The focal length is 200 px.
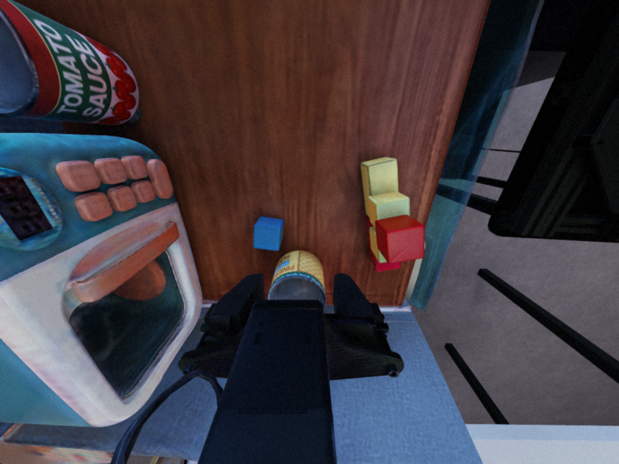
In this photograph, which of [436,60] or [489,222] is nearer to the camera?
[436,60]

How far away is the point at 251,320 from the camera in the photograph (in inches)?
2.76

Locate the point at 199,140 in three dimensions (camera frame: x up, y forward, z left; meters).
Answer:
(0.095, 0.204, 0.115)

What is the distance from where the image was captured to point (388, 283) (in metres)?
0.279

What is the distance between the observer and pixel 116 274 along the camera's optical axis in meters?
0.146

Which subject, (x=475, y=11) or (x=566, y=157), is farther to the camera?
(x=566, y=157)

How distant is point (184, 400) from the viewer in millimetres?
305

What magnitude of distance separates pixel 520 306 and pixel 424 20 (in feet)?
4.004

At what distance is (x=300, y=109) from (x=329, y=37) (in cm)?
5.9

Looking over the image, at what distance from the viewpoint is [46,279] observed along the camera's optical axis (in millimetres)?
112

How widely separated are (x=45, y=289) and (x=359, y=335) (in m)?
0.177

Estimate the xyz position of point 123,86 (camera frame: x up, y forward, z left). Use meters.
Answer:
(0.127, 0.170, 0.162)

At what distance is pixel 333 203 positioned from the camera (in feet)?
0.758

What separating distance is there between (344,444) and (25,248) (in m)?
0.410

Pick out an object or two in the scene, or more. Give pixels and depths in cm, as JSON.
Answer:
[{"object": "yellow cube", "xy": [381, 208], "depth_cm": 17.3}, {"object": "red block", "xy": [402, 246], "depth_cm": 15.5}, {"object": "long yellow block", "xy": [386, 168], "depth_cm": 18.7}, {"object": "blue block", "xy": [266, 225], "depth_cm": 21.3}]

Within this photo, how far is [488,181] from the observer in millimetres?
638

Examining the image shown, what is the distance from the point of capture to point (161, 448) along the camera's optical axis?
263 mm

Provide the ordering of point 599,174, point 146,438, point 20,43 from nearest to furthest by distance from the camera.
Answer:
point 20,43 < point 599,174 < point 146,438
